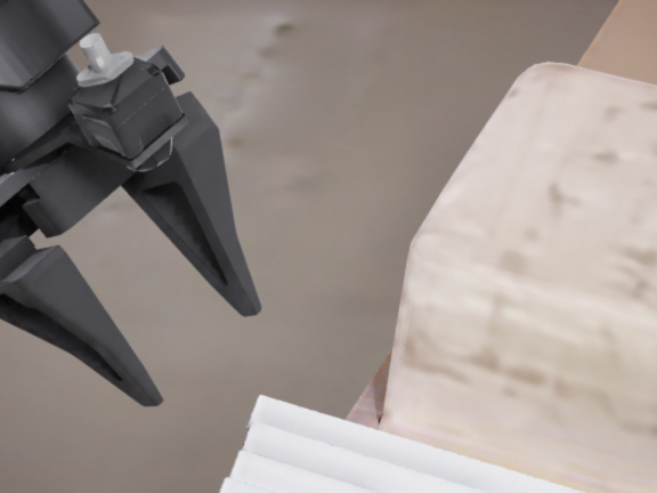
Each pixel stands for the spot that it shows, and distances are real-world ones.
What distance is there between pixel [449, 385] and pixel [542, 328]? about 5.1 cm
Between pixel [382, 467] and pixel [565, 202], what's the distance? about 21.3 cm
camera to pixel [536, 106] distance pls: about 115.1 cm
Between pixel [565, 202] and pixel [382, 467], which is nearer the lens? pixel [382, 467]
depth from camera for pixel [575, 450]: about 105.2 cm
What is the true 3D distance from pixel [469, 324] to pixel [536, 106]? about 14.9 cm
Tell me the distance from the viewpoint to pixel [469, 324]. about 104.4 cm
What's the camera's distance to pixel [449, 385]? about 105.9 cm
